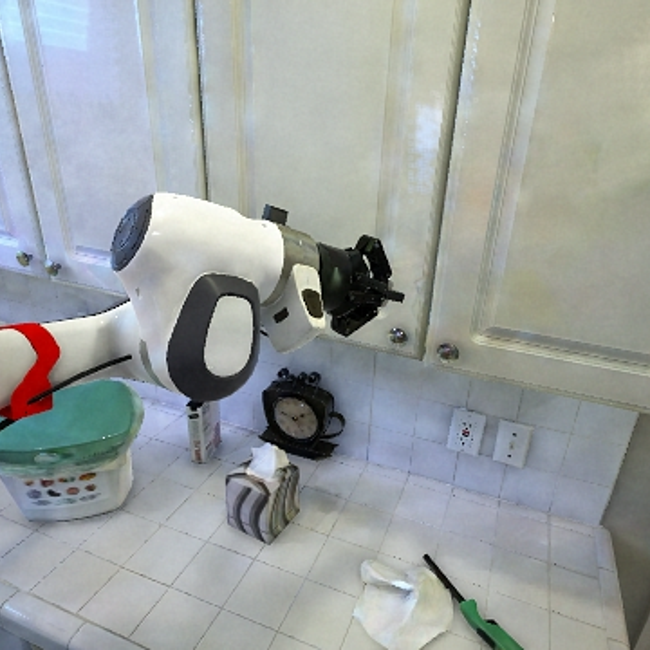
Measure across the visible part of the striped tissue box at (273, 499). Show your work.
True span ≈ 15.4 cm
Edges: (226, 499), (299, 499)
Apparent span = 299 - 226 = 73 px
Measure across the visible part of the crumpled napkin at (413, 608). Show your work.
True span ≈ 17.3 cm
Edges: (357, 601), (452, 614)
Apparent span = sqrt((452 - 357)^2 + (614 - 601)^2) = 96 px
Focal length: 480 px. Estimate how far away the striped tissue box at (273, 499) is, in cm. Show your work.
Distance from the camera = focal length * true span / apparent span = 480 * 15.4 / 73 = 101.3 cm
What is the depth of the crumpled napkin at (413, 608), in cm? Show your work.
Distance from the camera = focal length * true span / apparent span = 480 * 17.3 / 96 = 86.5 cm
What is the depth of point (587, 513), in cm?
107.5
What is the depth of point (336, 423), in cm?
122.5
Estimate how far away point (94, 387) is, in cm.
104.3
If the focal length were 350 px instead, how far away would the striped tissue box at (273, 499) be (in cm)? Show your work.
Distance from the camera = focal length * true span / apparent span = 350 * 15.4 / 73 = 73.8 cm
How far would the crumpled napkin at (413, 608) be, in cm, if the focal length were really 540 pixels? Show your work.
Distance from the camera = focal length * true span / apparent span = 540 * 17.3 / 96 = 97.3 cm
